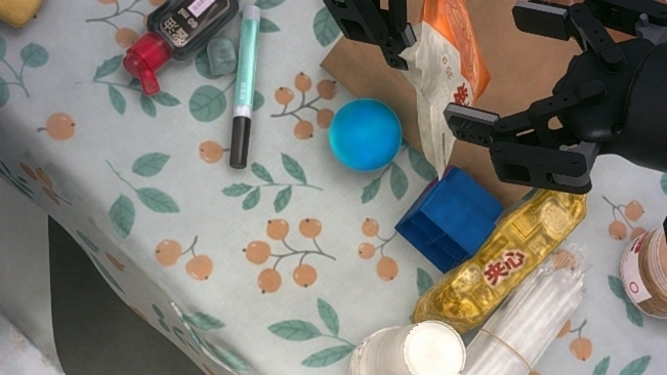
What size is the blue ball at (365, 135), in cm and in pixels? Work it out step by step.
Real span ≈ 6.2 cm
Edge pixels: (365, 98), (365, 171)
Span in pixels = 171 - 98 = 73 px
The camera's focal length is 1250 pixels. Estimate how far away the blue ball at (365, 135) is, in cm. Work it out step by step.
Distance from the camera = focal length · real span / span in pixels = 1250 · 6.2 / 73 = 106.2 cm
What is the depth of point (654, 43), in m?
0.759
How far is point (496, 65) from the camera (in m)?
0.970
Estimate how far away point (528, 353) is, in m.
1.075
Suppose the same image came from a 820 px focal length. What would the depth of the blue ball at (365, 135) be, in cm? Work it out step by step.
Distance from the camera = focal length · real span / span in pixels = 820 · 6.2 / 73 = 69.6 cm
